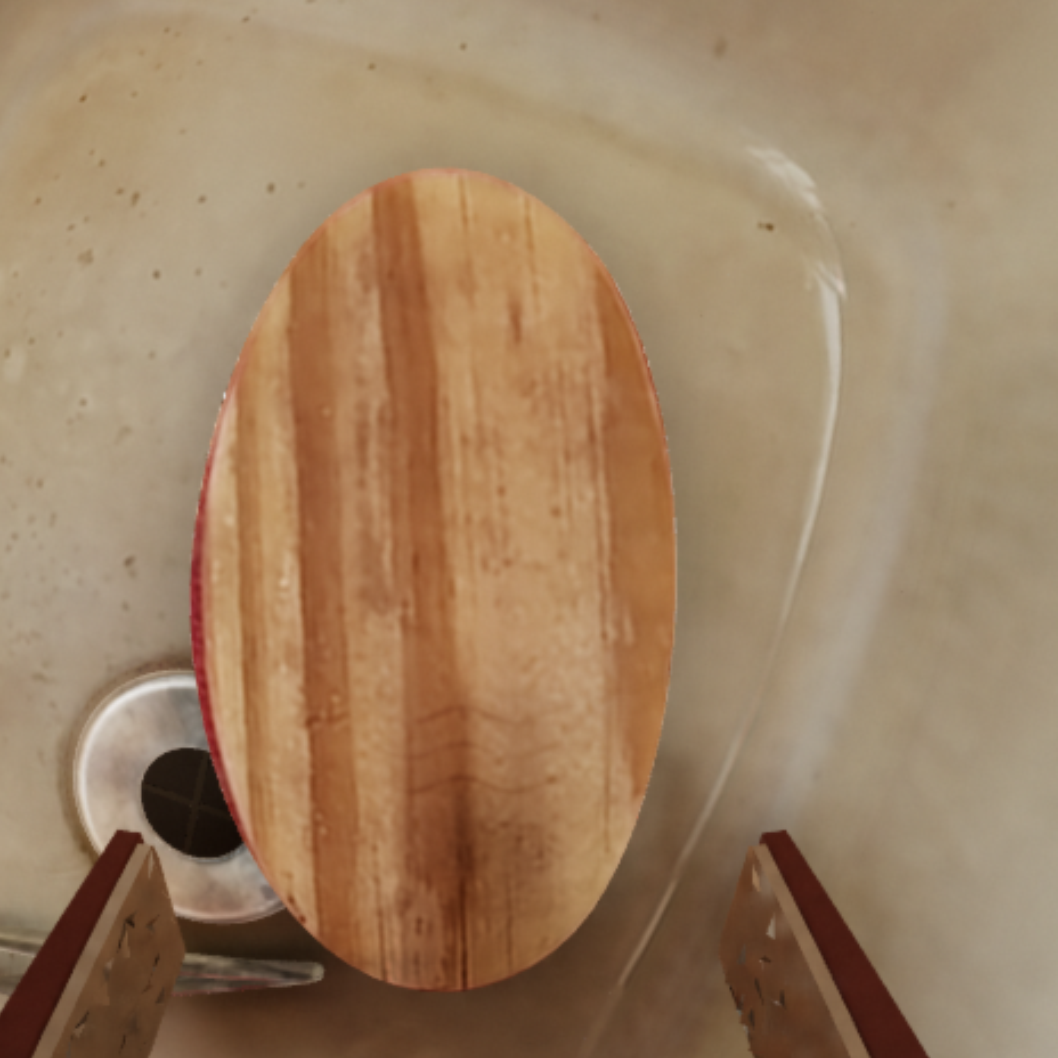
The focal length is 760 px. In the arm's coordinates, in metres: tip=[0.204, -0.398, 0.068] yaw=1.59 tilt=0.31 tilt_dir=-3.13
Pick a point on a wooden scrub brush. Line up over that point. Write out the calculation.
Wooden scrub brush: pixel (409, 826)
Going straight down, the gripper lands at: (451, 861)
Error right in the picture ~ -0.006 m
Error up in the picture ~ 0.006 m
Picture right, in the arm's axes = (cos(yaw), sin(yaw)) = (cos(1.59), sin(1.59)) = (-0.019, 1.000)
Picture up, in the arm's axes = (-sin(yaw), cos(yaw)) = (-1.000, -0.019)
Move = error right * picture right + error up * picture up = -0.006 * (-0.019, 1.000) + 0.006 * (-1.000, -0.019) = (-0.006, -0.006) m
Target = tip + move = (0.204, -0.398) + (-0.006, -0.006) = (0.198, -0.404) m
Distance to move = sqrt((-0.006)**2 + (-0.006)**2) = 0.008 m
Lined up before the move (within 0.02 m)? 0.008 < 0.02, so yes
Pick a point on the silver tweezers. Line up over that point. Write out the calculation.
Silver tweezers: pixel (197, 965)
Going straight down, the gripper lands at: (451, 861)
Error right in the picture ~ -0.055 m
Error up in the picture ~ -0.044 m
Picture right, in the arm's axes = (cos(yaw), sin(yaw)) = (cos(1.59), sin(1.59)) = (-0.019, 1.000)
Picture up, in the arm's axes = (-sin(yaw), cos(yaw)) = (-1.000, -0.019)
Move = error right * picture right + error up * picture up = -0.055 * (-0.019, 1.000) + (-0.044) * (-1.000, -0.019) = (0.045, -0.054) m
Target = tip + move = (0.204, -0.398) + (0.045, -0.054) = (0.249, -0.452) m
Distance to move = sqrt(0.045**2 + (-0.054)**2) = 0.070 m
Lined up before the move (within 0.02 m)? 0.070 >= 0.02, so no
